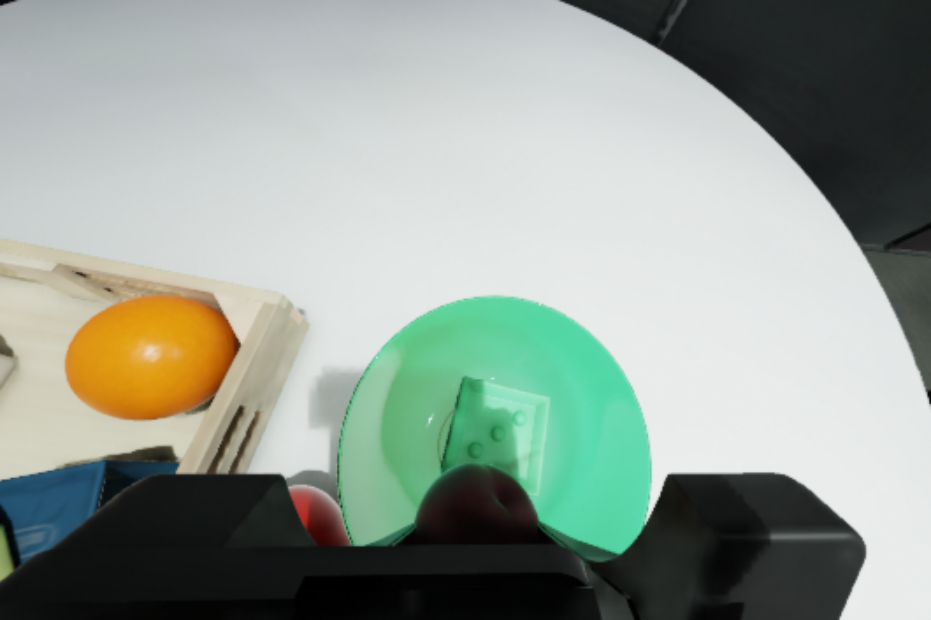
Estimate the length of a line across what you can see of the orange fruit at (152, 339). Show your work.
True span ≈ 6.5 cm
Endpoints: (152, 295), (152, 419)
Span in the image = 419 − 295 = 124 px
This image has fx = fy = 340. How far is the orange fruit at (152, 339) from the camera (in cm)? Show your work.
Distance = focal length × true span / span in the image = 340 × 6.5 / 124 = 17.8 cm
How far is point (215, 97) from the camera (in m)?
0.343
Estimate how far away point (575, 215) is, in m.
0.352
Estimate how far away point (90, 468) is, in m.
0.155
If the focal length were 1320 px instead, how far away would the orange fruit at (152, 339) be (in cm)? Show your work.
Distance = focal length × true span / span in the image = 1320 × 6.5 / 124 = 69.2 cm
